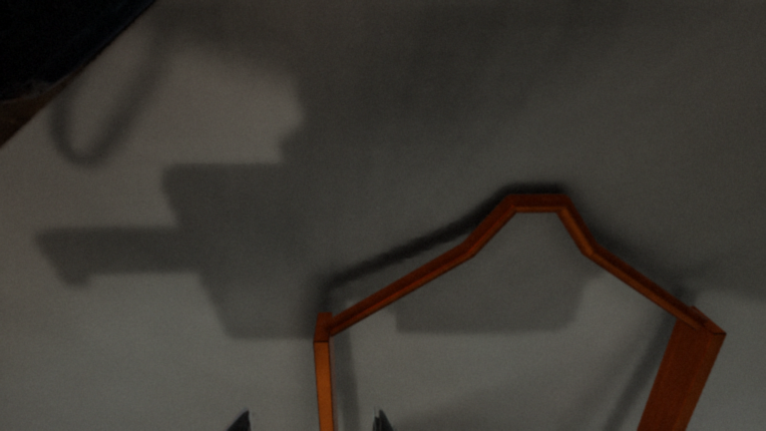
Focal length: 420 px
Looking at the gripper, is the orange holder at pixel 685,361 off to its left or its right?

Right, as far as I can tell.

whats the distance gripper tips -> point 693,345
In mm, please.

About 103 mm straight-line.

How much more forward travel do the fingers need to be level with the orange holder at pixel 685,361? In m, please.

About 0.015 m along the axis.

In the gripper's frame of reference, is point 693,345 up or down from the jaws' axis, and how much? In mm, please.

The TCP, moving up or down in the gripper's own frame to center on point 693,345, needs to go 11 mm up.

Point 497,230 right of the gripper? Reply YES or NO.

YES

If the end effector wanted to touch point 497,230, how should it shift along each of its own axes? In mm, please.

Move 44 mm right, 46 mm up and 11 mm forward.

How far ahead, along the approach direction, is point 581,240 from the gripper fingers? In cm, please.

1.1 cm more.

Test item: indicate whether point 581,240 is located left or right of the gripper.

Point 581,240? right.

